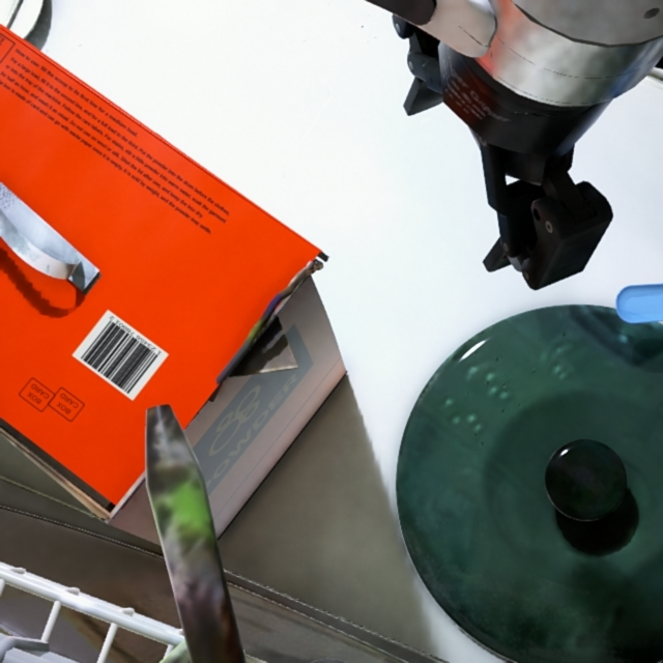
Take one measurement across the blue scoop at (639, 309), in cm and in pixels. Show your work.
Real size ≈ 2.5 cm
Edge pixels: (638, 285), (640, 323)
Size in pixels = sqrt((640 - 638)^2 + (323 - 285)^2) = 38 px
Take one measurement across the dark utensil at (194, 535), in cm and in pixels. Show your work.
Real size ≈ 2.3 cm
Edge pixels: (160, 543), (215, 531)
Size in pixels = sqrt((215 - 160)^2 + (543 - 531)^2) = 56 px
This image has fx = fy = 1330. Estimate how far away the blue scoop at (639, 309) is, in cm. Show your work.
Depth = focal length * real size / size in pixels = 1330 * 2.5 / 38 = 87.5 cm
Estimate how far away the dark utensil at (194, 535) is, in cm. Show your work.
Depth = focal length * real size / size in pixels = 1330 * 2.3 / 56 = 54.6 cm
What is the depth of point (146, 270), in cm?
66.5
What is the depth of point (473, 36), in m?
0.483
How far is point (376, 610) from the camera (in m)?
0.884
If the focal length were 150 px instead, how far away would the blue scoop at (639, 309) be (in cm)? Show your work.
Depth = focal length * real size / size in pixels = 150 * 2.5 / 38 = 9.9 cm
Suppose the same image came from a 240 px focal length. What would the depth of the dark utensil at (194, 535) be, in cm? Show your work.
Depth = focal length * real size / size in pixels = 240 * 2.3 / 56 = 9.9 cm
